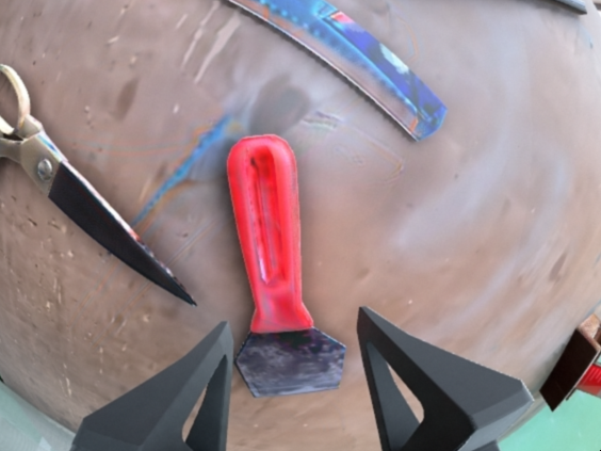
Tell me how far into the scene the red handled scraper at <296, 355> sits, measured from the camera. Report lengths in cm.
16.3 cm
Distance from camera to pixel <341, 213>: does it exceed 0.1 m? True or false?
True
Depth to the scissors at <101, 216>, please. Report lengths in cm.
10.9 cm
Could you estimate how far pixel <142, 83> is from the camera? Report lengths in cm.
9.9 cm
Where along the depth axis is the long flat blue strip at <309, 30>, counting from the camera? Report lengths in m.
0.096 m
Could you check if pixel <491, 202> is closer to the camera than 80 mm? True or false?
False
